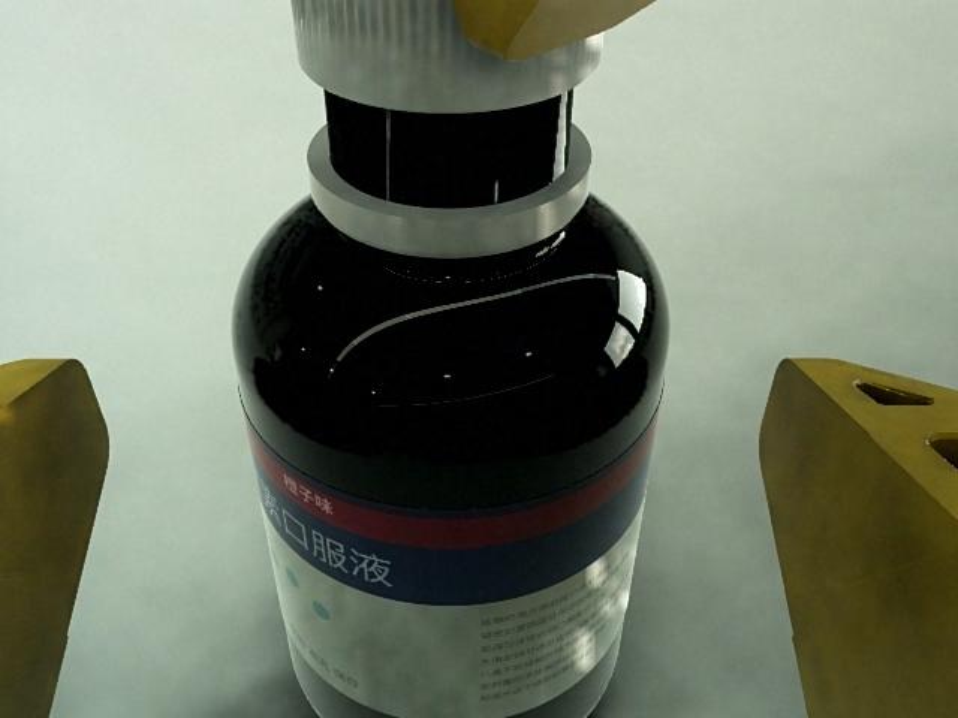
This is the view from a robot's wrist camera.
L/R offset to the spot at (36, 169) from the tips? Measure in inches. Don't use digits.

left: four inches

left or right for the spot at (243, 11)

left

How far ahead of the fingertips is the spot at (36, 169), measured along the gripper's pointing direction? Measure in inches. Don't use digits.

six inches

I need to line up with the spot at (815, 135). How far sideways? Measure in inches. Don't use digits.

right: four inches

